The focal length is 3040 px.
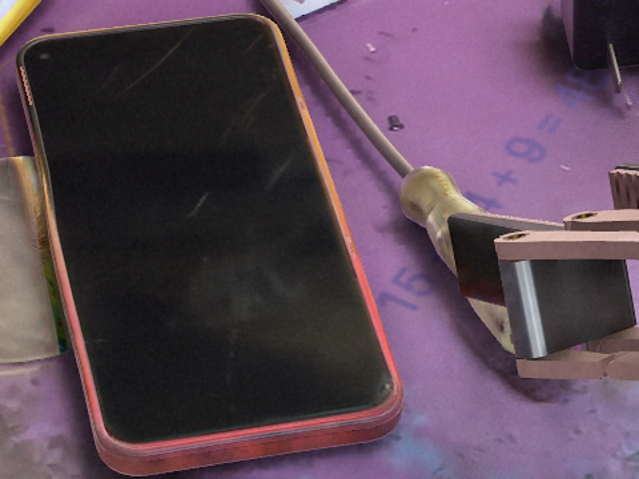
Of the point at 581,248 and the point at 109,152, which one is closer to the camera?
the point at 581,248

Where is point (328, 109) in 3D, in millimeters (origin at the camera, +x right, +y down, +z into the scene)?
(2, -36, 856)

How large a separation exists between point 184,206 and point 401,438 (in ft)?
0.312

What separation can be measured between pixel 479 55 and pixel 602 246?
0.747 feet

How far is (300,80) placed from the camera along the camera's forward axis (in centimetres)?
86.6

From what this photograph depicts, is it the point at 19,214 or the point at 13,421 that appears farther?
the point at 19,214

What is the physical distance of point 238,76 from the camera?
2.797 ft

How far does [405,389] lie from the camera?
77.6 cm

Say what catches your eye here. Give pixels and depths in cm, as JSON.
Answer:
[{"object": "black smartphone", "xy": [260, 280], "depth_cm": 79.2}]

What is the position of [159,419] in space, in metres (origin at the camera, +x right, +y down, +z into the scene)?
(-0.040, 0.045, 0.754)

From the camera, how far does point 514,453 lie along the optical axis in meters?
0.759

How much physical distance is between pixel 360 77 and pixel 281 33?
26mm

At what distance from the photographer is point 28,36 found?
2.896 ft

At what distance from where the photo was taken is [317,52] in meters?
0.863

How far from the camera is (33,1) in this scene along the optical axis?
877mm

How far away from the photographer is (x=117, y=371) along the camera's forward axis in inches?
30.16

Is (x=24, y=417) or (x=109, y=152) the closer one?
(x=24, y=417)

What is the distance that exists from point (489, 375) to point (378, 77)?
0.122 m
